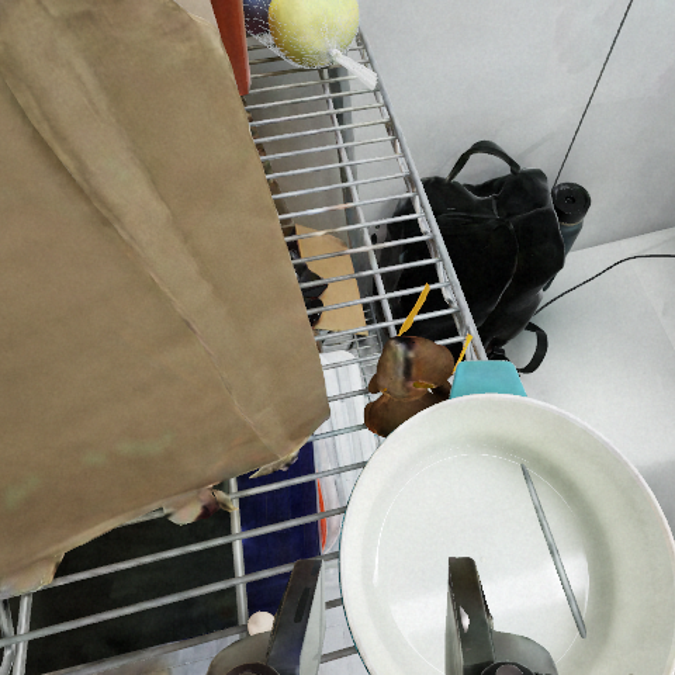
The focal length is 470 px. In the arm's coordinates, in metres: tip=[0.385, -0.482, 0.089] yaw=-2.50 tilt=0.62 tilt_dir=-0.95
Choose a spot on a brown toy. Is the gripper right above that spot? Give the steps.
Brown toy: pixel (415, 376)
Spot straight below the gripper: (387, 587)
Gap right in the picture ≈ 0.014 m
Gap up in the picture ≈ 0.093 m
Picture right, in the arm's axes = (cos(yaw), sin(yaw)) = (cos(-2.50), sin(-2.50)) = (-0.801, -0.598)
Picture up, in the arm's axes = (-sin(yaw), cos(yaw)) = (0.598, -0.801)
Move = gap right × picture right + gap up × picture up = 0.014 × (-0.801, -0.598) + 0.093 × (0.598, -0.801) = (0.044, -0.083) m
New position = tip + move = (0.385, -0.482) + (0.044, -0.083) = (0.429, -0.565) m
Length of the move = √(0.044² + (-0.083)²) = 0.094 m
Lined up (within 0.02 m)? 0.094 ≥ 0.02, so no
